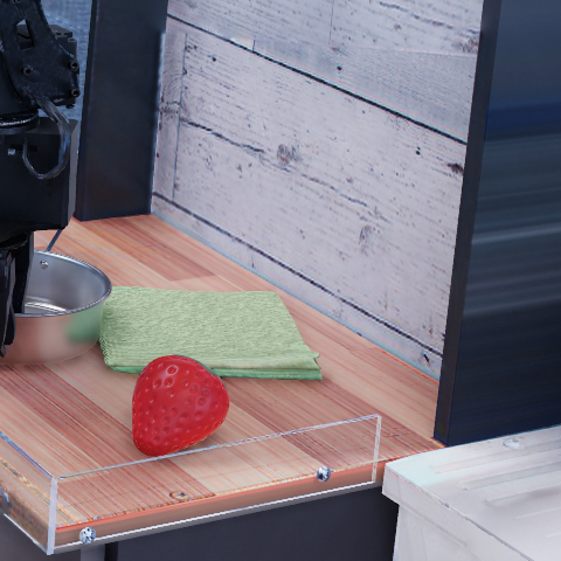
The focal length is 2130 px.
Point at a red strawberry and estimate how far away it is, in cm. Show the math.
Pixel: (182, 418)
Opposite edges: (132, 405), (228, 405)
Span in the image = 228 - 132 = 96 px
Real span ~ 4.2 cm
Distance = focal length * real span / span in the image = 2130 * 4.2 / 96 = 93.2 cm
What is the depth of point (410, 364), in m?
1.04
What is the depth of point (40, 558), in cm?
90.4
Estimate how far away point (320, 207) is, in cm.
108.6
